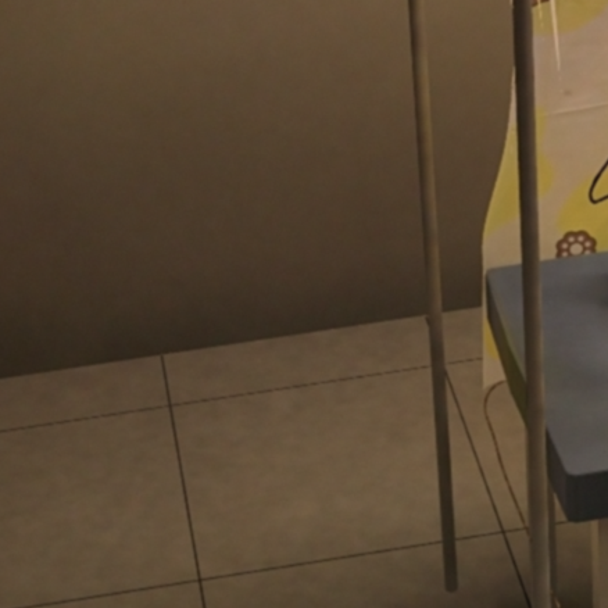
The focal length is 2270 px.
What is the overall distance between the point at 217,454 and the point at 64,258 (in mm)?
557

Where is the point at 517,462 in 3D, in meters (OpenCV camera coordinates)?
(0.434, 0.324, 4.625)

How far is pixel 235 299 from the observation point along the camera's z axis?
5.02m

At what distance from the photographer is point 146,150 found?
15.718 feet

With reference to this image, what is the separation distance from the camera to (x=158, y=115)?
4.75 m

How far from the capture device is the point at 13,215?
4827 mm

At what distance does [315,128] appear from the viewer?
4822 mm

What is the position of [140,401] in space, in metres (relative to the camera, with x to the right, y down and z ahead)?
(-0.353, 0.212, 4.919)

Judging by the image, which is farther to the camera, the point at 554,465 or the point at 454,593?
the point at 454,593

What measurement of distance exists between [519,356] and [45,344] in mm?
1662

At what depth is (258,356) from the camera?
503.1 centimetres

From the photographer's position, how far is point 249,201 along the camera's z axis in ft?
16.05

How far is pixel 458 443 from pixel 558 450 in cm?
129.7

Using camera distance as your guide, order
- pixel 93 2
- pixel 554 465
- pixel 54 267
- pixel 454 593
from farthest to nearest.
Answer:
pixel 54 267 > pixel 93 2 > pixel 454 593 > pixel 554 465

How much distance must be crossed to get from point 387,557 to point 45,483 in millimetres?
767

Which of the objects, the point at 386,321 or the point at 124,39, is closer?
the point at 124,39

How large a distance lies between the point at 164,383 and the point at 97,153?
0.54 metres

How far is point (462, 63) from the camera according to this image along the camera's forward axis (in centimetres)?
479.0

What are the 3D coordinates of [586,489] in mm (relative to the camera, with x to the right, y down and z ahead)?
(419, 275, 3367)

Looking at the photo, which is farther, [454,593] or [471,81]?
[471,81]

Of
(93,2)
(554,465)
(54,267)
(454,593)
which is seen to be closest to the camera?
(554,465)

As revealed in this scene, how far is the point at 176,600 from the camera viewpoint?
4.35 meters

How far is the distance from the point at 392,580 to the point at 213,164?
3.365 ft
